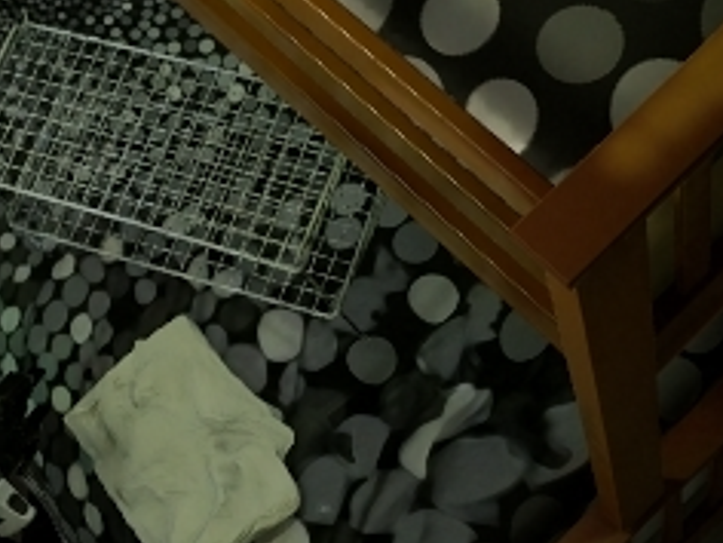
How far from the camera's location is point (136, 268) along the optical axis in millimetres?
2371

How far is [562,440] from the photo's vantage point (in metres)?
2.070

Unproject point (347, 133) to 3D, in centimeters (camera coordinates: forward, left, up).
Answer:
(155.7, 1.4, 14.4)

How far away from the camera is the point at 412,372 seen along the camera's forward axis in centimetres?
222.3

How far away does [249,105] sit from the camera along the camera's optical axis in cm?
246.8

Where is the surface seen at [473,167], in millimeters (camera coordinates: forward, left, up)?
(1223, -92, 85)

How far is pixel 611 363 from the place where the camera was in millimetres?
1318

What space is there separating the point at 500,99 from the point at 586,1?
0.120m

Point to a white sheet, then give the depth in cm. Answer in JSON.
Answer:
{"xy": [185, 431], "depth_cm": 224.1}

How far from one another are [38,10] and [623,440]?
4.860 ft

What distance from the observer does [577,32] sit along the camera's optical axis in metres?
1.359

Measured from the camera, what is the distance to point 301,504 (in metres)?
2.148

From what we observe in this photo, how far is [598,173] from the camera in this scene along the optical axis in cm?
109.9
